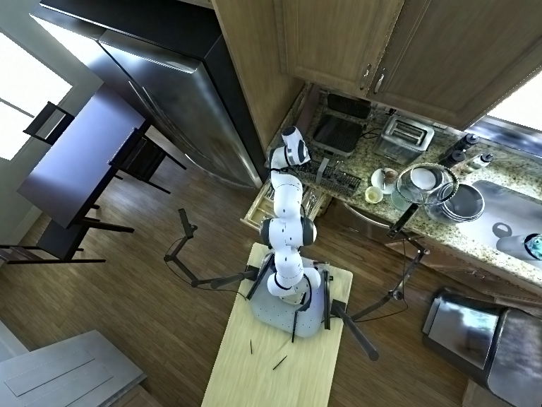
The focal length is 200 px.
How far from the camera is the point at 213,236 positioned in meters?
2.35

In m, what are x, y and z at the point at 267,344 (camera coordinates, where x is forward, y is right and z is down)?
(1.257, -0.024, 0.873)

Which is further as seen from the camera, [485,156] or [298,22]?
[485,156]

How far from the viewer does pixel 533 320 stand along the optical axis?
1246mm

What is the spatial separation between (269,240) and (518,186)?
61.92 inches

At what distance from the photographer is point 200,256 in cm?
231.1

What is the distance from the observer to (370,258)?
81.16 inches

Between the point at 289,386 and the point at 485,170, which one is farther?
the point at 485,170

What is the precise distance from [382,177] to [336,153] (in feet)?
1.09

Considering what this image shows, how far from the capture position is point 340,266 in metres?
2.08

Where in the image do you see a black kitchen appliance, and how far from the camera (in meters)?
(332,135), 1.374 meters

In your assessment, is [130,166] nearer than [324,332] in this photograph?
No

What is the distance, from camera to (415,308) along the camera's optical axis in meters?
1.90

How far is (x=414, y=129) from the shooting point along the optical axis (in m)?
1.21

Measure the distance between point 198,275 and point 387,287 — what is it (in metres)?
1.96

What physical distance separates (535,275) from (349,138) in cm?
124.7

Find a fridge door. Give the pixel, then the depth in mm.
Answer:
(166,90), 831 mm

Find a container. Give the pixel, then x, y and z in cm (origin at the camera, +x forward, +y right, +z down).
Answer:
(425, 189), at (111.1, 84.5, -7.5)

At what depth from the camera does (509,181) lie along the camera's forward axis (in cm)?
123.0

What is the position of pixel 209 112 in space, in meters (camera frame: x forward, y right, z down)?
(0.827, -0.249, -0.370)
